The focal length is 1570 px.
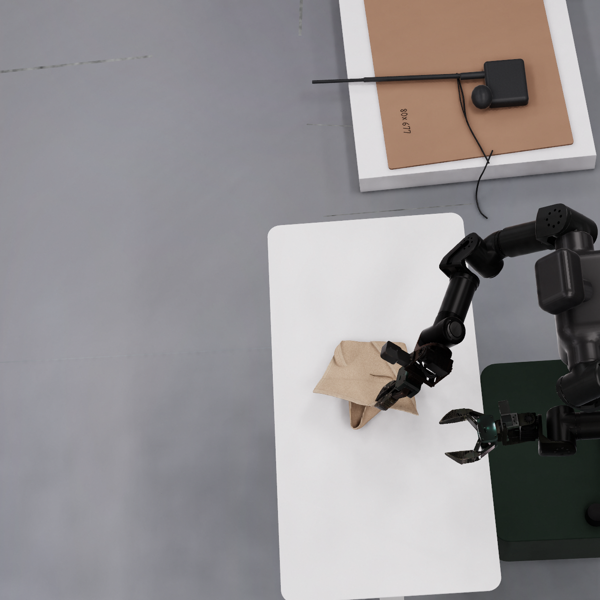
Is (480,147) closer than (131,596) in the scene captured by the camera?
No

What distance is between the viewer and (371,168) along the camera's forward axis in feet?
18.711

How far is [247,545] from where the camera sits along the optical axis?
5.178m

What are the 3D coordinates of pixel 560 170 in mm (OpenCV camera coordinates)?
(954, -474, 5725)

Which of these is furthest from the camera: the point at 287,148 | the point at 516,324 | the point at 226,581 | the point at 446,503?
the point at 287,148

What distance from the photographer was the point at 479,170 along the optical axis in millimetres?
5688

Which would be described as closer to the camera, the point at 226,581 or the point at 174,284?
the point at 226,581

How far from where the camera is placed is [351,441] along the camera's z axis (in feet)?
14.652

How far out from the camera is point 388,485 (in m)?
4.395

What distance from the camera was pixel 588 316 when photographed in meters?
3.959

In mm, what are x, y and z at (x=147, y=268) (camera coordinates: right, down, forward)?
(-554, -115, 5700)

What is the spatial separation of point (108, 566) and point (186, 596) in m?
0.285

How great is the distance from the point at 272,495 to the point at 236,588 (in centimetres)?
33.6

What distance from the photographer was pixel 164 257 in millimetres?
5714

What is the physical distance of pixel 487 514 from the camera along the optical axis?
4.334 metres

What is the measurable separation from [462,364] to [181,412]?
1257 mm

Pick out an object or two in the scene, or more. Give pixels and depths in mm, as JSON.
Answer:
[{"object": "white box", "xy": [573, 94], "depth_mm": 5775}, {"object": "black box", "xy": [514, 91], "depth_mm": 5732}]

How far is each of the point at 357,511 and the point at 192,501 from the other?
3.428 feet
